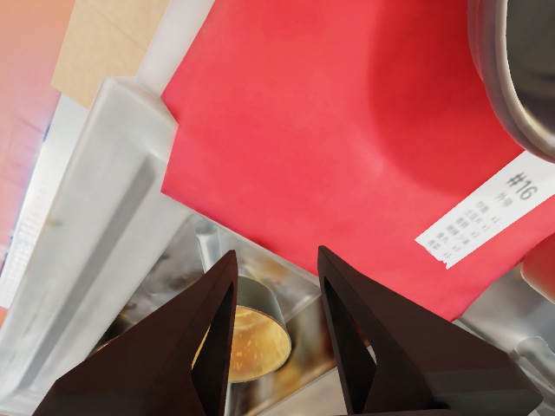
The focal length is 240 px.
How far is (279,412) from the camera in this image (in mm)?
395

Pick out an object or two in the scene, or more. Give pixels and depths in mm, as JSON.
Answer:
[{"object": "white paper order slip", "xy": [527, 191], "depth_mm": 193}]

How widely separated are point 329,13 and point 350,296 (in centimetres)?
15.1

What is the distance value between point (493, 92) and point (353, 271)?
0.104 meters

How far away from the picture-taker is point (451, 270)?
0.769ft

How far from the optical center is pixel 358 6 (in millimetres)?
133

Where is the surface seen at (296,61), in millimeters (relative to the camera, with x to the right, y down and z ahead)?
(11, -90, 145)

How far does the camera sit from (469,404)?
4.0 centimetres

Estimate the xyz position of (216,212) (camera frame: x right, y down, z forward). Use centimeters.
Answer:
(-4.7, 0.4, 18.4)

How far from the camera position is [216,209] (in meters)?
0.183

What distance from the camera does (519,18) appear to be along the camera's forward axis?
13.5 cm

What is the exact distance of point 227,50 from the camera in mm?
141

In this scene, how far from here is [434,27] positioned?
0.139 meters

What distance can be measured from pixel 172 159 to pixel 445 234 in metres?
0.235

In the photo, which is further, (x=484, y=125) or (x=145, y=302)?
(x=145, y=302)

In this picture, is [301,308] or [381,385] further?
[301,308]

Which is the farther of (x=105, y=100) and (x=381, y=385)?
(x=105, y=100)

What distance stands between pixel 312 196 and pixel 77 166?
6.54 inches
